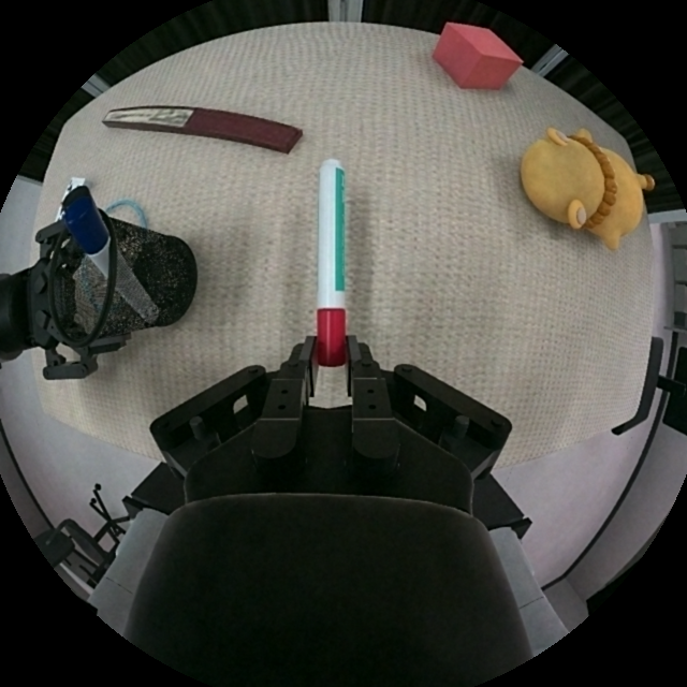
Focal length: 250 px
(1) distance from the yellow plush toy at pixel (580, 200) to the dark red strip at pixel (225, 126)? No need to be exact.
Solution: 34 centimeters
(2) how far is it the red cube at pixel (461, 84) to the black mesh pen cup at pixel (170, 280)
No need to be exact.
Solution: 37 centimeters
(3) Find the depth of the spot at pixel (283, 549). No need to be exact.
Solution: 2 centimeters
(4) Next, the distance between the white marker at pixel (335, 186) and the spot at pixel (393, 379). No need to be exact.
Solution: 12 centimeters
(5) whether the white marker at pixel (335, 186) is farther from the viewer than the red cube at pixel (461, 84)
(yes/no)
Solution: No
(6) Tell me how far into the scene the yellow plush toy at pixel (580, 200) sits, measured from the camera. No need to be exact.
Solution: 13 centimeters
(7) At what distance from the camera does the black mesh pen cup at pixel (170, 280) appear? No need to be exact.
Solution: 15 centimeters
